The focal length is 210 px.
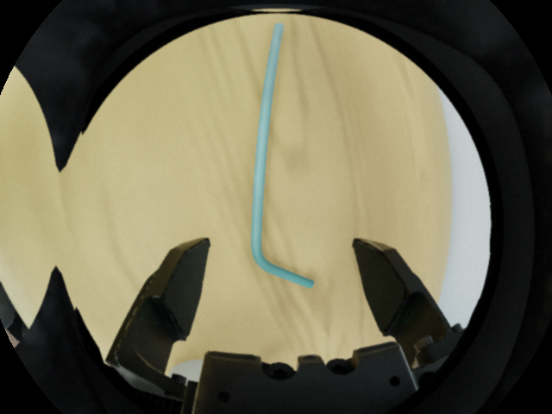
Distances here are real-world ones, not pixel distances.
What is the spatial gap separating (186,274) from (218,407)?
0.062 metres

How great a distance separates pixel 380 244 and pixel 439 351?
0.192 ft

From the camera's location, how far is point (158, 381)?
37 millimetres

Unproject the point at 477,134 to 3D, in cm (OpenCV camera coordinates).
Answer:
(1.5, -0.5, 0.9)

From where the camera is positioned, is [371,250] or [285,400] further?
[371,250]

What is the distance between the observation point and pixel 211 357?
26mm

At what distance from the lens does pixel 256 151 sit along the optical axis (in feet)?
0.427

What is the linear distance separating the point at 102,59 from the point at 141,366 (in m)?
0.068

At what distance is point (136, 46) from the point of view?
0.9 centimetres

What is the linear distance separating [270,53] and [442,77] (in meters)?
0.149

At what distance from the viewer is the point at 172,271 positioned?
6.4 cm

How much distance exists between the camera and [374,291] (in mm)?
78

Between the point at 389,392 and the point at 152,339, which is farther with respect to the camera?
the point at 152,339

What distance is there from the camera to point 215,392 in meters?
0.020

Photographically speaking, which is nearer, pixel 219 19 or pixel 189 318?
pixel 219 19

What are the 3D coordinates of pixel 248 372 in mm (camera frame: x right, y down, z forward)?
(-4, 25, 24)

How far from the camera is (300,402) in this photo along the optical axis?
19mm

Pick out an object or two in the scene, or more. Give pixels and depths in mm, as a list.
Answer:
- teal bent straw (262, 146): 128 mm
